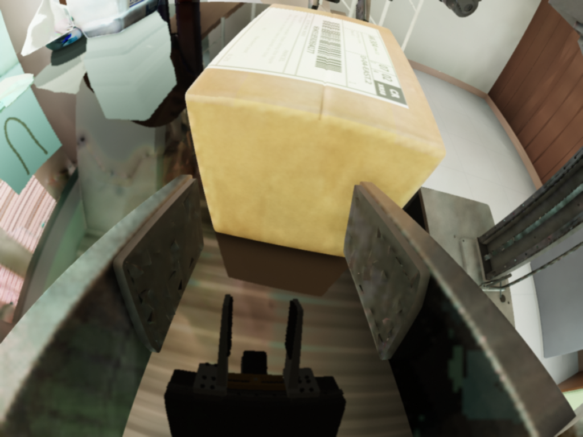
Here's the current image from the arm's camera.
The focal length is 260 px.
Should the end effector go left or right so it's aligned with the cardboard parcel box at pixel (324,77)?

Right.

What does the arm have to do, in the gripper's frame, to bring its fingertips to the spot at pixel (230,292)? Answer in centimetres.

Left 2.5 centimetres, down 5.6 centimetres, forward 2.8 centimetres.

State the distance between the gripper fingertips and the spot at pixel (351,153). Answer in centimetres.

Approximately 3.1 centimetres.

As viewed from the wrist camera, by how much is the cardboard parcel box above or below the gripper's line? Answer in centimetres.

Up 4.3 centimetres.

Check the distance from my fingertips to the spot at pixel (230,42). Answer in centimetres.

Approximately 7.8 centimetres.

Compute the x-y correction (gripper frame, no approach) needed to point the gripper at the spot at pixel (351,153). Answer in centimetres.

Right 2.5 centimetres, up 1.8 centimetres.

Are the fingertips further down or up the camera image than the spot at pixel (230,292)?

Up.

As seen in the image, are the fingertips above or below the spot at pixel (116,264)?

Above.

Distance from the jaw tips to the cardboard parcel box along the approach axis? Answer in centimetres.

Approximately 2.3 centimetres.

